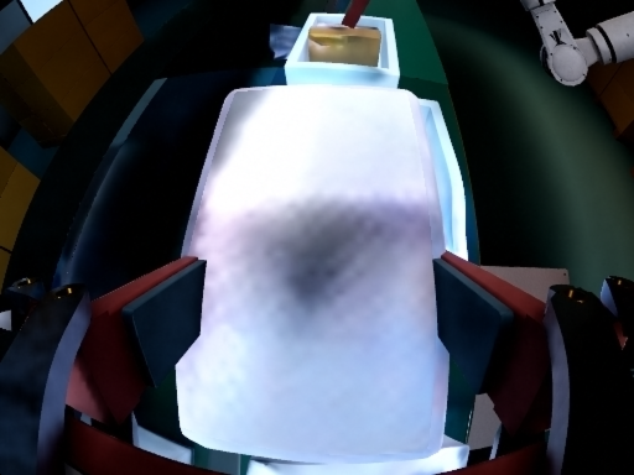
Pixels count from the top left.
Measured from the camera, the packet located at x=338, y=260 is 7.6 centimeters away.
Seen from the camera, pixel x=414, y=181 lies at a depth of 8.4 centimeters.
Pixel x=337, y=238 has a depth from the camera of 7.8 centimeters.
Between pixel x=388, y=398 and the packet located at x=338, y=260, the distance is 4.1 centimeters.
